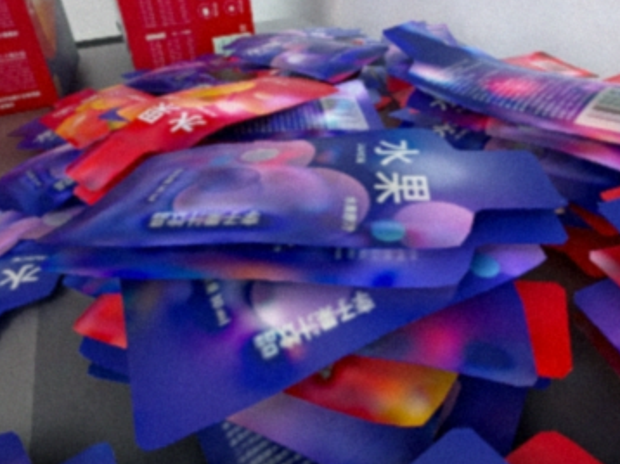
depth of the spot at pixel <407, 172>
Answer: 13.5 cm.
depth of the spot at pixel <9, 212>
Answer: 26.9 cm.
depth of the spot at pixel <25, 270>
Answer: 22.3 cm.
depth of the spot at pixel <115, 191>
Answer: 15.2 cm.
depth of the spot at pixel <194, 343>
Answer: 11.2 cm.
depth of the spot at pixel <35, 219>
Answer: 25.8 cm.
Depth to the spot at pixel <14, 390>, please.
Answer: 17.9 cm.
